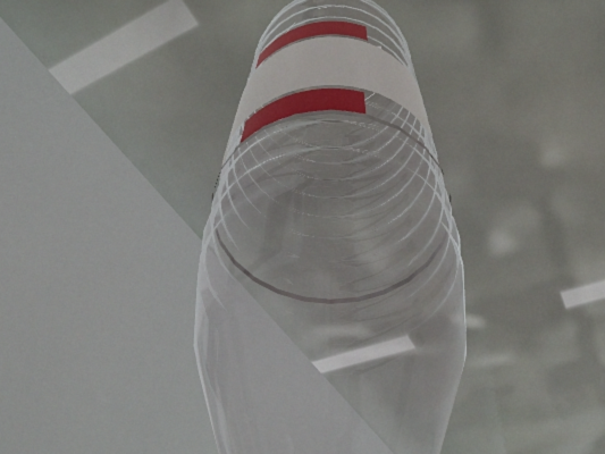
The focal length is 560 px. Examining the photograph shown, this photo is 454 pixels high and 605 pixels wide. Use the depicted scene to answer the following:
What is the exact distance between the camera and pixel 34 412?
0.193 meters

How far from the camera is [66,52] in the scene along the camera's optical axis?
0.253m

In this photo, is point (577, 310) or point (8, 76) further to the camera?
point (577, 310)

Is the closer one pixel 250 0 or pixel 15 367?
pixel 15 367

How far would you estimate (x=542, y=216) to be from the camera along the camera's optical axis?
303 mm

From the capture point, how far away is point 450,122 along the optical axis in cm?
26.6

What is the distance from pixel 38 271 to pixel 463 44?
0.197 meters

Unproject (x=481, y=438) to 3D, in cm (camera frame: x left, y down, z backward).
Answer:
(-15.3, 18.1, -47.1)

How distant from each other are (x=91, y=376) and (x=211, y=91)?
13.5 cm

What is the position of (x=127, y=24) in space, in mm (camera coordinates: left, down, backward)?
(75, -88, -243)

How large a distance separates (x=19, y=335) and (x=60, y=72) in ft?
0.414

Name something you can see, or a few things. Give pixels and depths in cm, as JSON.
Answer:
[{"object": "empty bottle", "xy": [345, 324], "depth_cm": 9.2}]

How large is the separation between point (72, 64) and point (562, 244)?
0.275 metres

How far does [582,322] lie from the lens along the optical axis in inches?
14.25

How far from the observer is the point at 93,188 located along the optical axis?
0.849 feet

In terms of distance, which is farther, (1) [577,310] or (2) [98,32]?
(1) [577,310]

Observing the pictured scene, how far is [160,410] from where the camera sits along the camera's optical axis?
0.248m

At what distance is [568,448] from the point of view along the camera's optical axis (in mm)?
477
